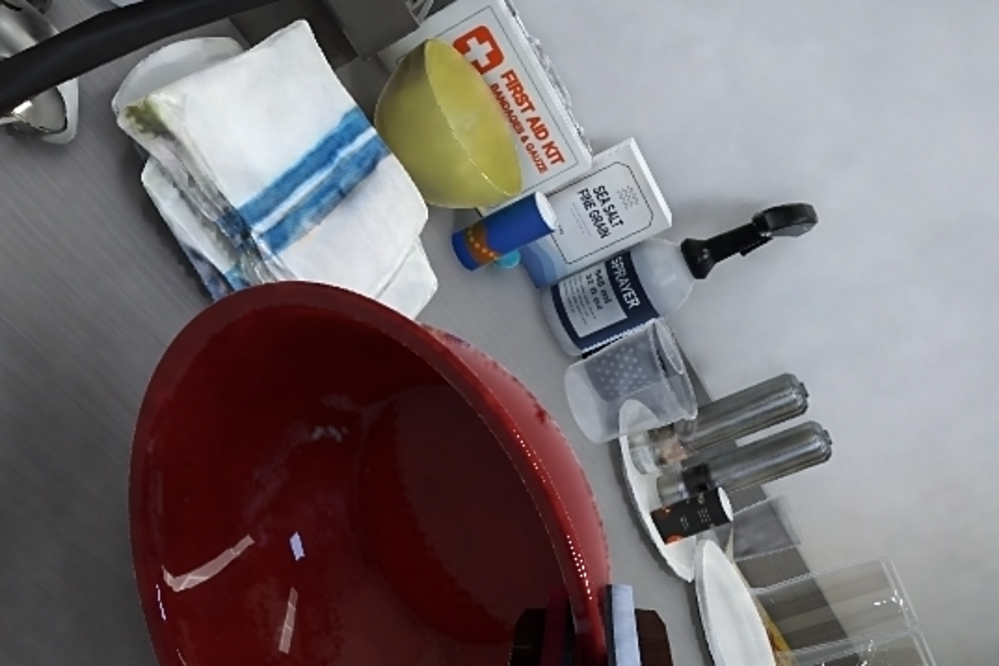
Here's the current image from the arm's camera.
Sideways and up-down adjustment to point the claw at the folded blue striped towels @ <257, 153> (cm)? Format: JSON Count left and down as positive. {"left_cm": 17.6, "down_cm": -11.8}
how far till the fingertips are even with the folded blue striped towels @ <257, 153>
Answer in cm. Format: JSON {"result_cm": 22.4}
